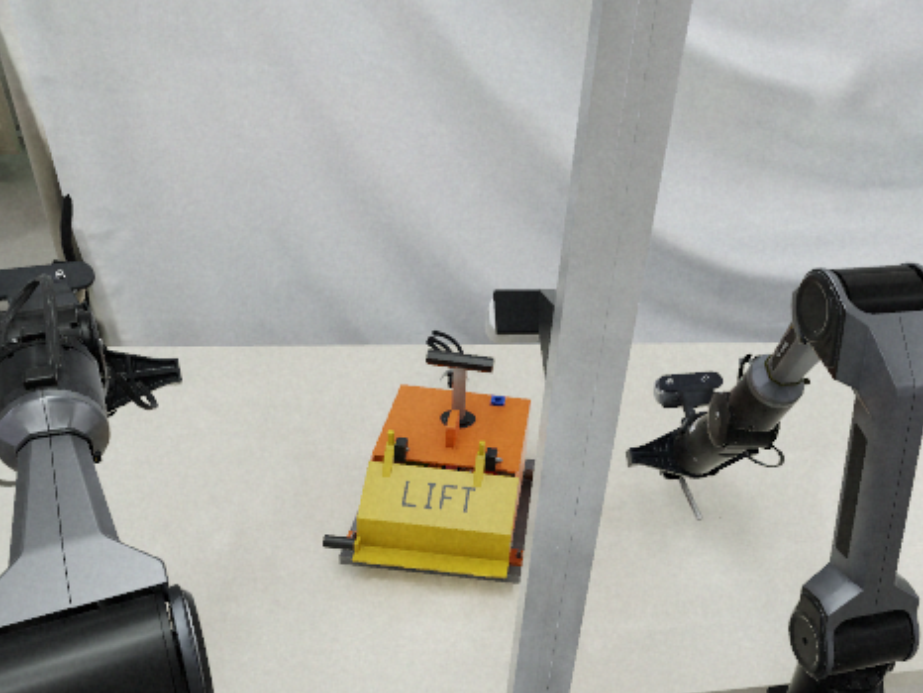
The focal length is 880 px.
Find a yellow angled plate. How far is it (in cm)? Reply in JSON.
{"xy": [444, 519], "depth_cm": 94.5}
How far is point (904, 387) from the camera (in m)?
0.649
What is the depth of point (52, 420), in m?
0.478
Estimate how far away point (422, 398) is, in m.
1.077
